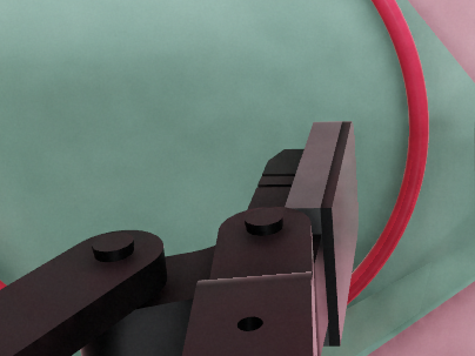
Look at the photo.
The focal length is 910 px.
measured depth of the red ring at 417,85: 0.186 metres
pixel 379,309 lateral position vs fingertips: 0.007 metres to the left
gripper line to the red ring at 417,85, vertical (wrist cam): 0.007 metres up
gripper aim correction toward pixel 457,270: 0.010 metres to the right, then 0.037 metres down
